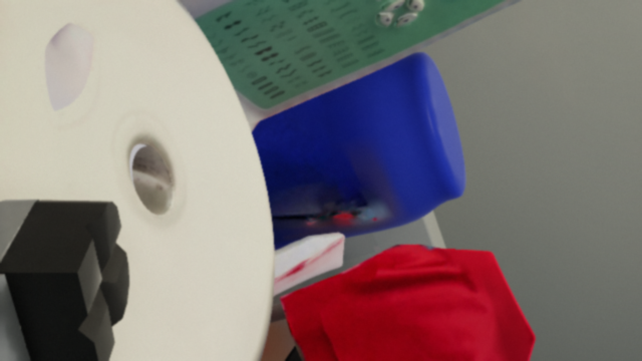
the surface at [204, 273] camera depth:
188 mm
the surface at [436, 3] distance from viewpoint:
371 mm
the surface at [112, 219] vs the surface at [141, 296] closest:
the surface at [112, 219]
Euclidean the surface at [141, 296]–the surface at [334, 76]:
269 mm
